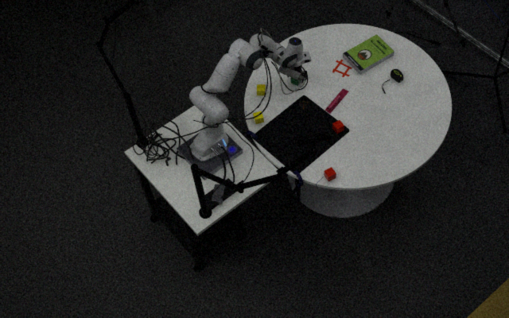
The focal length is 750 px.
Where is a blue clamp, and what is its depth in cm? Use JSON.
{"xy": [297, 187], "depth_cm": 414.2}
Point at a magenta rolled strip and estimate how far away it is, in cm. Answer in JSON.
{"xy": [343, 94], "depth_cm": 441.2}
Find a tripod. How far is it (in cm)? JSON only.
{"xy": [445, 4], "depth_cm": 525.4}
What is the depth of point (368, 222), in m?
4.81
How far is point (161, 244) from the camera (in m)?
4.82
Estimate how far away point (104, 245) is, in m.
4.84
